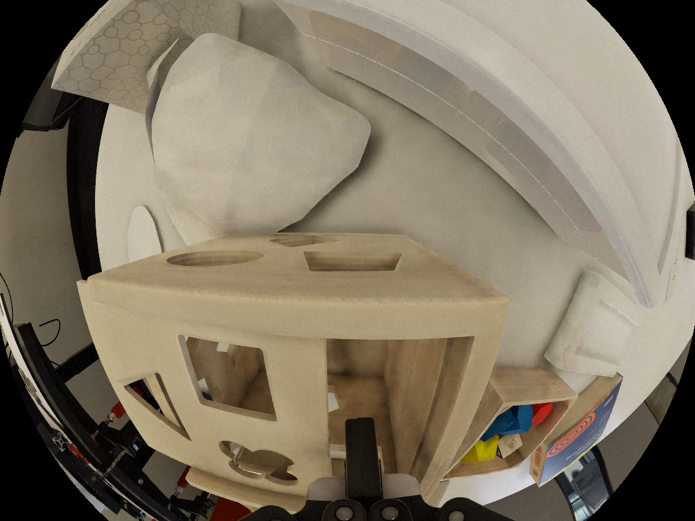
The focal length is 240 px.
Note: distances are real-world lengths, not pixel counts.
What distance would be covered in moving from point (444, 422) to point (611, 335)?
378 millimetres

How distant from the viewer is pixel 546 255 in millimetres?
184

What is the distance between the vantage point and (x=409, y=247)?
120 mm

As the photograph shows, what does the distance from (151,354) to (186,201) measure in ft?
0.40

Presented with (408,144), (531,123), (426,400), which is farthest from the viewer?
(408,144)

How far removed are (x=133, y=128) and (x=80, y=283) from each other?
219 millimetres

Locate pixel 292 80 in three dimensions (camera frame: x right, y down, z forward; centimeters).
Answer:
(-3.1, -10.3, 11.0)

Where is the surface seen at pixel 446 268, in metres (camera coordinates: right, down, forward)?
(0.034, 0.003, 0.079)

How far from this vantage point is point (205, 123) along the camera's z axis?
11.3cm

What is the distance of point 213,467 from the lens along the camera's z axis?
0.09 metres

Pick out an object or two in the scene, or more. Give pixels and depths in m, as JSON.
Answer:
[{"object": "crumpled white sheet", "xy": [250, 129], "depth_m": 0.121}, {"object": "wooden shape sorter cube", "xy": [430, 349], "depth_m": 0.084}, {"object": "white packing tray", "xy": [601, 340], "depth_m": 0.191}]

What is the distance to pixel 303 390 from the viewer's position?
2.76 inches

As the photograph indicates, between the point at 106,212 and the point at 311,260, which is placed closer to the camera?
the point at 311,260

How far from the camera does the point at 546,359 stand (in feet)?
0.69

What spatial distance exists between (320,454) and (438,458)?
4.8cm

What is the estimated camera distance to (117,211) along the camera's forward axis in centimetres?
19.1

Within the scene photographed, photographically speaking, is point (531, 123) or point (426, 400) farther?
point (426, 400)

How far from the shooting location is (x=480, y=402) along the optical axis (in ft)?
0.59
